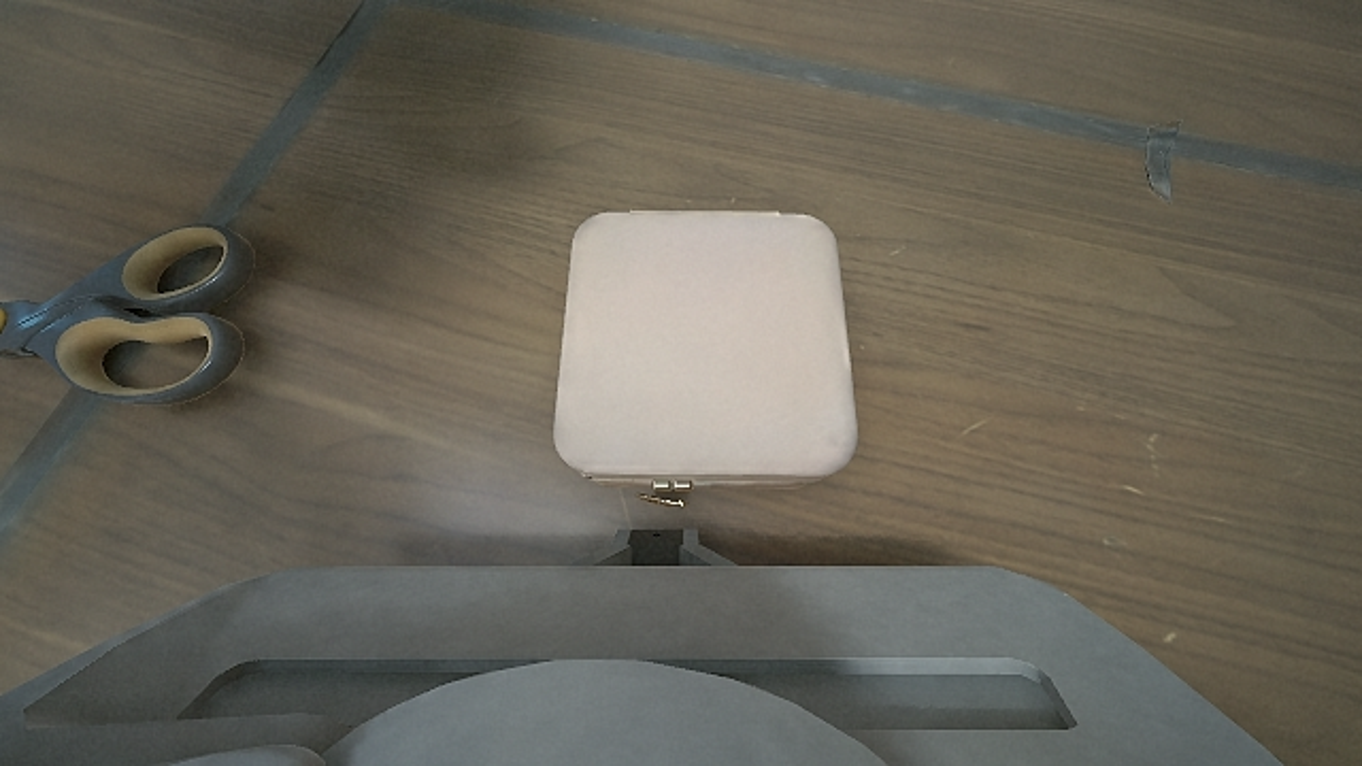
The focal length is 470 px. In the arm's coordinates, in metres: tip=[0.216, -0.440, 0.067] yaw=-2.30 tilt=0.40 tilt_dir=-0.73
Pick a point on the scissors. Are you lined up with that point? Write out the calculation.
Scissors: at (35, 332)
Where the gripper would land: (659, 546)
Gap right in the picture ≈ -0.259 m
Gap up in the picture ≈ 0.083 m
Picture right, in the arm's axes = (cos(yaw), sin(yaw)) = (cos(-2.30), sin(-2.30)) = (-0.666, -0.746)
Picture up, in the arm's axes = (-sin(yaw), cos(yaw)) = (0.746, -0.666)
Move = gap right × picture right + gap up × picture up = -0.259 × (-0.666, -0.746) + 0.083 × (0.746, -0.666) = (0.234, 0.138) m
Target = tip + move = (0.216, -0.440) + (0.234, 0.138) = (0.450, -0.302) m
Length of the move = √(0.234² + 0.138²) = 0.272 m
Lined up (within 0.02 m)? 0.272 ≥ 0.02, so no
